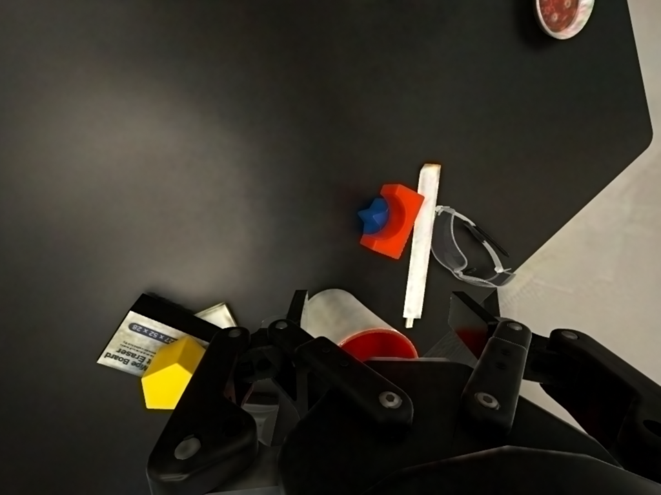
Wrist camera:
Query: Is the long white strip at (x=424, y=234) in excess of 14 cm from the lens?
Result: yes
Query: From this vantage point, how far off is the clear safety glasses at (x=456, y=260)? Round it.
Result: approx. 30 cm
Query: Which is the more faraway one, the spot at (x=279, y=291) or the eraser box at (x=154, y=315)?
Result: the spot at (x=279, y=291)
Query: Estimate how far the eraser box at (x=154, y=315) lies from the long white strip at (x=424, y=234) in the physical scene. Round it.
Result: approx. 29 cm
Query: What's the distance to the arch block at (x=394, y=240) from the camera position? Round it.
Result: approx. 23 cm
